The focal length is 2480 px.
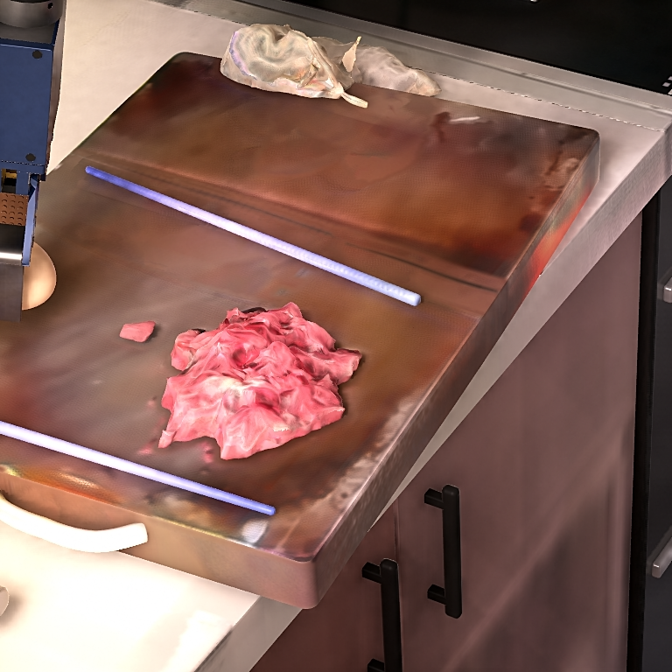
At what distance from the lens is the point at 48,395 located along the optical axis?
1429 mm

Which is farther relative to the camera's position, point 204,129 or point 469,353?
point 204,129

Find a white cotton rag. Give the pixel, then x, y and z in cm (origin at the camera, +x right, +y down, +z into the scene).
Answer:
(337, 64), at (0.1, -18.4, 168.6)

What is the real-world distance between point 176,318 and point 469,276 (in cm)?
17.9

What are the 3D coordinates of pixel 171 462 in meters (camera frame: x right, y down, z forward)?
(-0.091, 0.070, 1.378)

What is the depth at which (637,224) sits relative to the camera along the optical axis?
1.754 metres

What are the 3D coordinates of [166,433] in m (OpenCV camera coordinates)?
(-0.094, 0.054, 1.384)

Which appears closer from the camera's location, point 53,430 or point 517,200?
point 53,430

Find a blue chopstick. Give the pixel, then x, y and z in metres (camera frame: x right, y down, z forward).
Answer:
(279,243), at (-0.035, -0.057, 1.528)

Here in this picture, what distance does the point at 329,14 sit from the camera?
72.15 inches

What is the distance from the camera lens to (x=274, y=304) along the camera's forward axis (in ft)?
4.884

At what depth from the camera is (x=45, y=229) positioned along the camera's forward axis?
1.562 meters

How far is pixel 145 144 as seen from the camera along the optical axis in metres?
1.634

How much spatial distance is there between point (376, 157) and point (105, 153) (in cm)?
17.8

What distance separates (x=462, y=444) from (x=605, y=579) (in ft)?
1.216

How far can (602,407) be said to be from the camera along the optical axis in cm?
180.0

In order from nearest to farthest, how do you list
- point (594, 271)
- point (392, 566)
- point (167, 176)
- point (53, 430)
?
point (53, 430), point (392, 566), point (167, 176), point (594, 271)

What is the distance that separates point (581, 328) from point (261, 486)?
1.392 feet

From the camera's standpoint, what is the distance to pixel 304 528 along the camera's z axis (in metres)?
1.330
